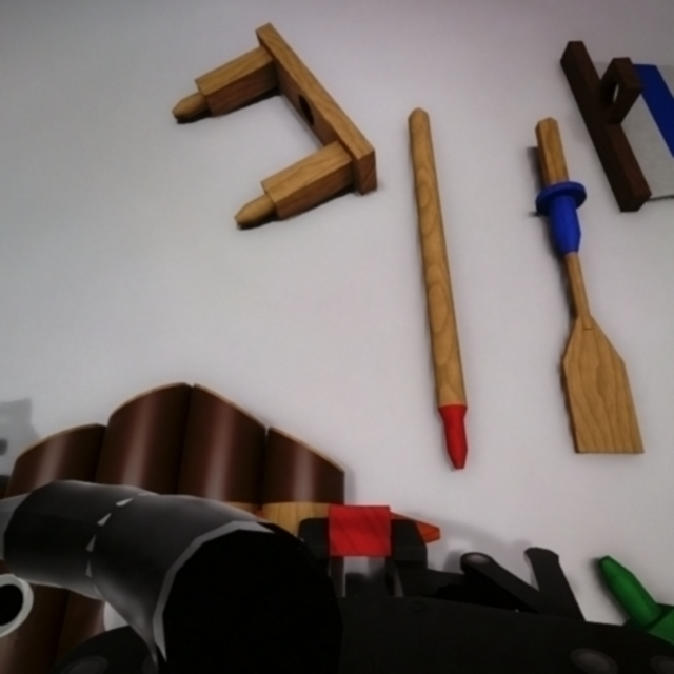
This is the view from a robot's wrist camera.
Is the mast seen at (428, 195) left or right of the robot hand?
I'm going with right.

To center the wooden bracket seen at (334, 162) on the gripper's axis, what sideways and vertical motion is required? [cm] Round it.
Move 1 cm to the left and 15 cm up.

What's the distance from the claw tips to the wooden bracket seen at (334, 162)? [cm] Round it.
I estimate 18 cm.

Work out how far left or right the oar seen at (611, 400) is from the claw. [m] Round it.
My estimate is 0.11 m to the right.

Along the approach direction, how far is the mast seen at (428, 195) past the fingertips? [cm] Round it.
Approx. 10 cm.

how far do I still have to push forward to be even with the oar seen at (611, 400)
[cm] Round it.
Approx. 6 cm.

